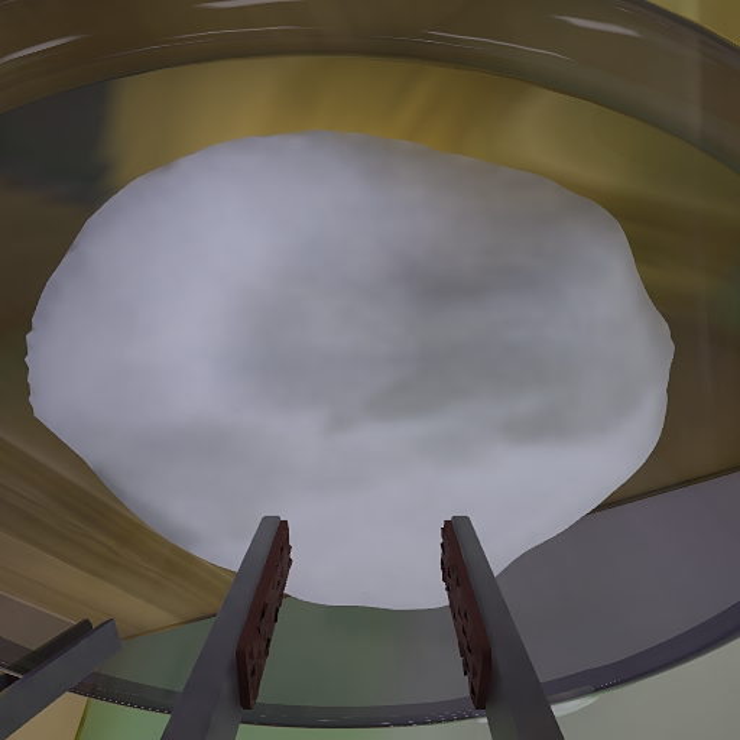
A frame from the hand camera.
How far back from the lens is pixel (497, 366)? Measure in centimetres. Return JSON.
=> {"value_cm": 11.3}
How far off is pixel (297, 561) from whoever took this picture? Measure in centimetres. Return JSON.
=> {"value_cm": 22.7}
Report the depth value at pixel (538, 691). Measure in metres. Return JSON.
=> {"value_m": 0.067}
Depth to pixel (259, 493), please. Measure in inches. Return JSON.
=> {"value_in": 7.7}
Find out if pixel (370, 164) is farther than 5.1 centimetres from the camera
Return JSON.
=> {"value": true}
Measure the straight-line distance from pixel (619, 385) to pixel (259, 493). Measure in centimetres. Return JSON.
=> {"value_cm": 16.5}
